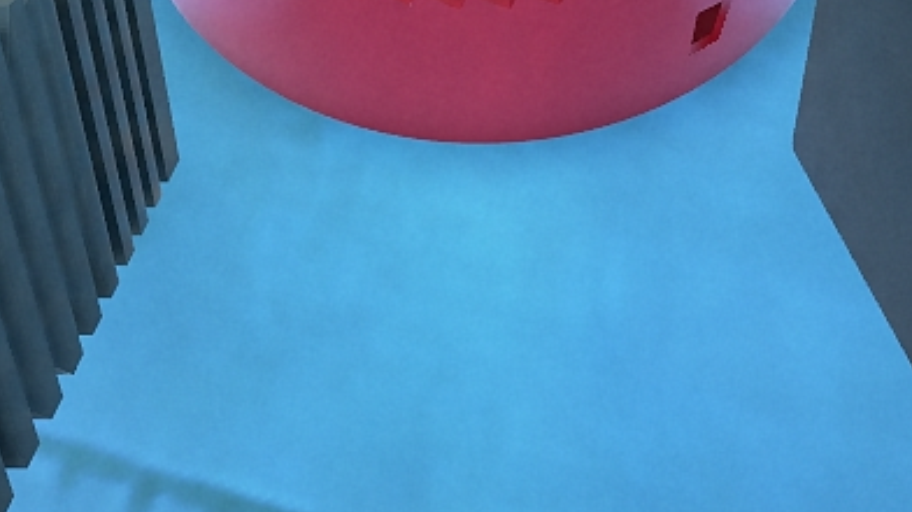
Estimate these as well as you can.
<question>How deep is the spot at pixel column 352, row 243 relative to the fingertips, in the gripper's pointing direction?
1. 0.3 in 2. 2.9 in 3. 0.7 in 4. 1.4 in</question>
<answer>4. 1.4 in</answer>
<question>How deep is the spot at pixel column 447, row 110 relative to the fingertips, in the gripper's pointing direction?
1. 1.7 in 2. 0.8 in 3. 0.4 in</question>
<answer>1. 1.7 in</answer>
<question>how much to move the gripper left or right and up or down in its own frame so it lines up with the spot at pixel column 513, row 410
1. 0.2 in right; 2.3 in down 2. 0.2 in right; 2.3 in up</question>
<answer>1. 0.2 in right; 2.3 in down</answer>
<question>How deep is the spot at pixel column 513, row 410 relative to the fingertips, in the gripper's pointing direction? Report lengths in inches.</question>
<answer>0.6 in.</answer>
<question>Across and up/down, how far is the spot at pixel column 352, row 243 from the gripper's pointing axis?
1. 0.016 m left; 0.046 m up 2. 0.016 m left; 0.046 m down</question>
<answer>2. 0.016 m left; 0.046 m down</answer>
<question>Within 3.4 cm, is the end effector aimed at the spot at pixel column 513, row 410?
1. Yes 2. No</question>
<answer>2. No</answer>
